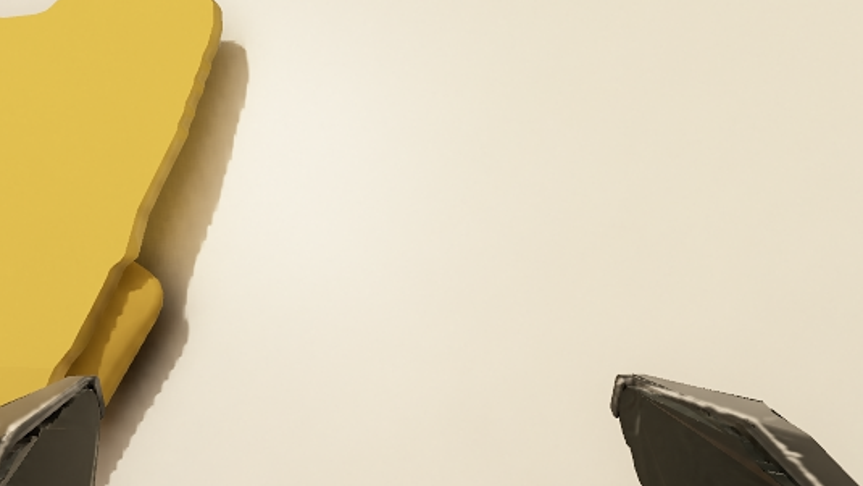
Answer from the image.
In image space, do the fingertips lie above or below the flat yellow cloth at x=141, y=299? The fingertips appear below the flat yellow cloth at x=141, y=299 in the photo.
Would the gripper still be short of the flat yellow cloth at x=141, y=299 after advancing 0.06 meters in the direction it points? Yes
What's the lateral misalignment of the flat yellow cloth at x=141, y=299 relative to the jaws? The side offset from the fingertips to the flat yellow cloth at x=141, y=299 works out to 4.7 centimeters to the left.
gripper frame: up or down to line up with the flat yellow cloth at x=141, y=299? To aim directly at the flat yellow cloth at x=141, y=299, the end effector must shift, in its own frame, down.
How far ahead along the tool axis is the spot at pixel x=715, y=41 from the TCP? The axial distance from the jaws to the spot at pixel x=715, y=41 is 11.2 centimeters.
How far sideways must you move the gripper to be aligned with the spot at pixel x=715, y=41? The arm's lateral step to align the jaws with the spot at pixel x=715, y=41 is 9.2 centimeters to the right.
